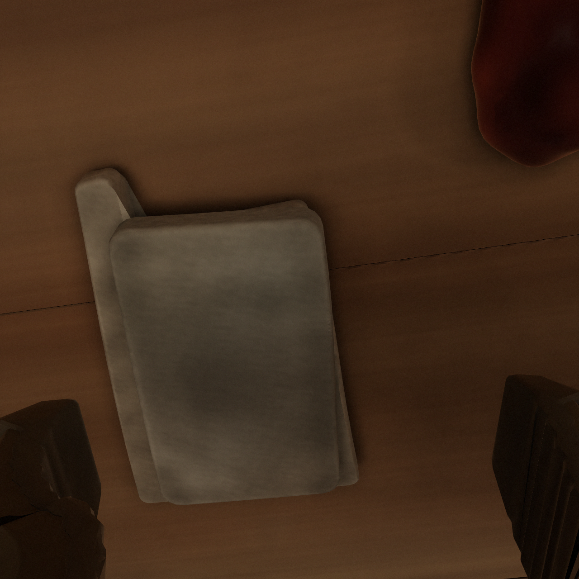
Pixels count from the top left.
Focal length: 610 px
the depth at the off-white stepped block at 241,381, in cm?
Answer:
17.4 cm
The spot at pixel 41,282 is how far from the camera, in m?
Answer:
0.181 m
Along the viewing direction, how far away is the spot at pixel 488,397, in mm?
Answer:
203 mm
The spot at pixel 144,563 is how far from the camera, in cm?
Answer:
24.4 cm
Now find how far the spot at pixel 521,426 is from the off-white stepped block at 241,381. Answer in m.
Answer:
0.077 m
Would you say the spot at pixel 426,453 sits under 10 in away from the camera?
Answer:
yes
